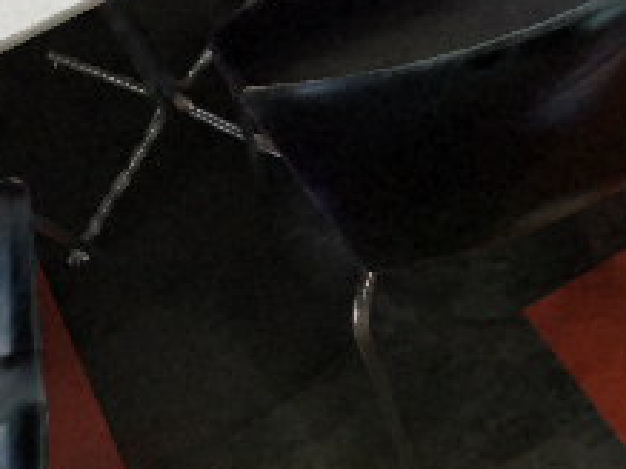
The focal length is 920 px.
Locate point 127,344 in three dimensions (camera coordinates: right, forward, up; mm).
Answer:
(-298, 1454, -176)

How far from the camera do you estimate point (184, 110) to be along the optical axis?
1556 mm

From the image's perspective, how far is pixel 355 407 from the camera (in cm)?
134.3

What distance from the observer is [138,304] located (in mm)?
1481

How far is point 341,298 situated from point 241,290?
0.159m

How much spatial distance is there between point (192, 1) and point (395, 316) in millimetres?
752

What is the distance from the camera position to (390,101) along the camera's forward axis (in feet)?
2.080

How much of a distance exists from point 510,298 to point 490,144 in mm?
690

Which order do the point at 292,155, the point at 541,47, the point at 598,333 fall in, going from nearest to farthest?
the point at 541,47
the point at 292,155
the point at 598,333

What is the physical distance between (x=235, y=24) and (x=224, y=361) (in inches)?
21.88

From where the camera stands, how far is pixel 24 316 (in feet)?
3.189

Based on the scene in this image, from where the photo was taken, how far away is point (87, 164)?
162.3 centimetres

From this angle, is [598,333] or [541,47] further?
[598,333]

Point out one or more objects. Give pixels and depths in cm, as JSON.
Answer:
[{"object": "chair", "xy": [450, 61], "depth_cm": 60.1}]

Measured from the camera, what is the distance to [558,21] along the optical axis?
0.589 meters

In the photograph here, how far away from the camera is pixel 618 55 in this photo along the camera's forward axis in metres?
0.651

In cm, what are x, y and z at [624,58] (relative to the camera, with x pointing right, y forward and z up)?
(20.9, 66.0, 12.1)

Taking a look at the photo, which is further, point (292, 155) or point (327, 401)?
point (327, 401)
